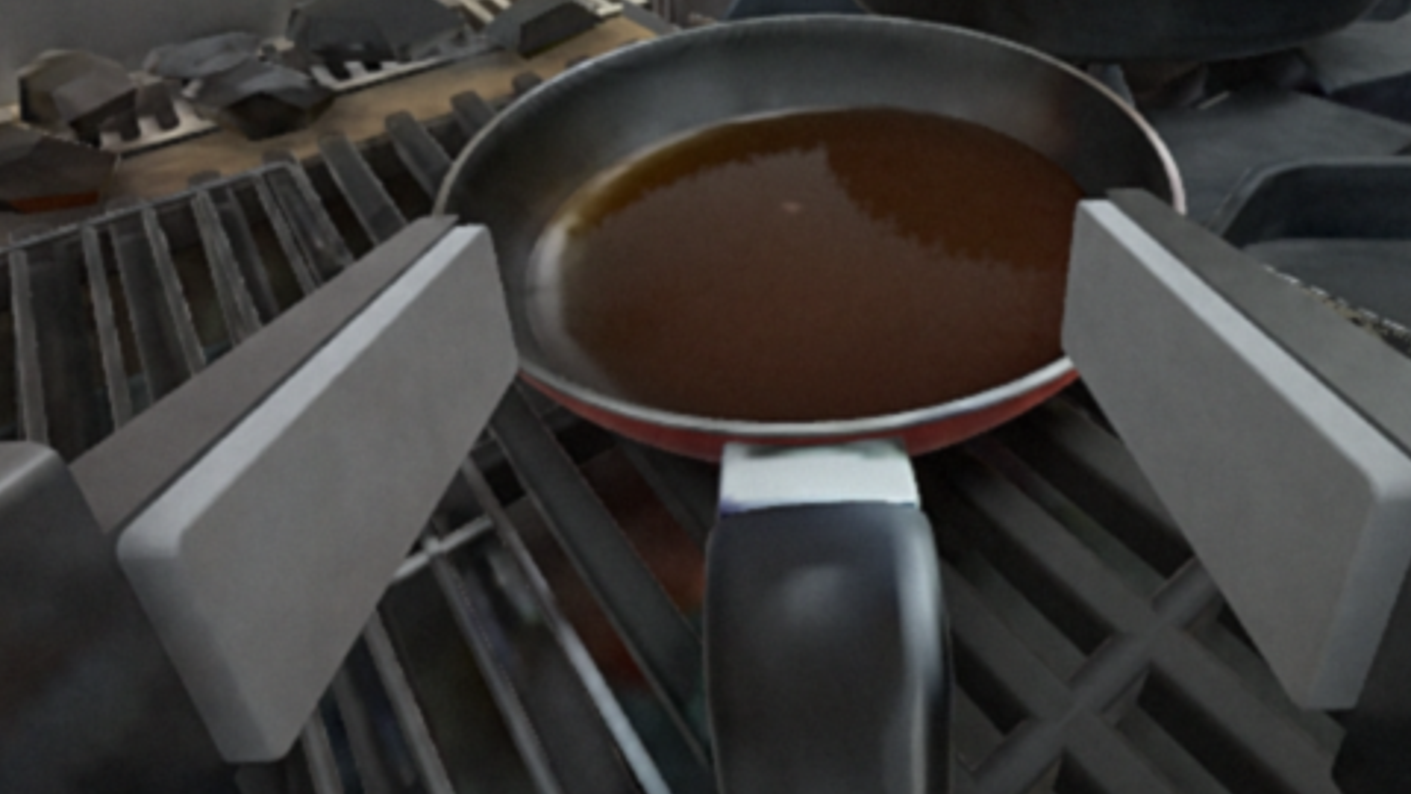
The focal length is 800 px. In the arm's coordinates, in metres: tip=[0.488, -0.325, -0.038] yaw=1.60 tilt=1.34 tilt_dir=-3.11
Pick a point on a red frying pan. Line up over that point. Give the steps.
Red frying pan: pixel (739, 316)
Where the gripper would land: (813, 542)
Offset right in the picture ≈ -0.017 m
Offset up in the picture ≈ 0.085 m
Picture right, in the arm's axes = (cos(yaw), sin(yaw)) = (cos(1.60), sin(1.60)) = (-0.029, 1.000)
Picture up, in the arm's axes = (-sin(yaw), cos(yaw)) = (-1.000, -0.029)
Move = offset right × picture right + offset up × picture up = -0.017 × (-0.029, 1.000) + 0.085 × (-1.000, -0.029) = (-0.085, -0.019) m
Target = tip + move = (0.488, -0.325) + (-0.085, -0.019) = (0.403, -0.344) m
Length of the move = √((-0.085)² + (-0.019)²) = 0.087 m
Lined up to begin with (within 0.02 m)? 0.087 ≥ 0.02, so no
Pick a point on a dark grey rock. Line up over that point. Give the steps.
Dark grey rock: pixel (318, 27)
Where the gripper would land: (813, 542)
Offset right in the picture ≈ -0.229 m
Offset up in the picture ≈ 0.328 m
Picture right, in the arm's axes = (cos(yaw), sin(yaw)) = (cos(1.60), sin(1.60)) = (-0.029, 1.000)
Picture up, in the arm's axes = (-sin(yaw), cos(yaw)) = (-1.000, -0.029)
Move = offset right × picture right + offset up × picture up = -0.229 × (-0.029, 1.000) + 0.328 × (-1.000, -0.029) = (-0.321, -0.239) m
Target = tip + move = (0.488, -0.325) + (-0.321, -0.239) = (0.167, -0.564) m
Length of the move = √((-0.321)² + (-0.239)²) = 0.400 m
Lined up to begin with (within 0.02 m)? 0.400 ≥ 0.02, so no
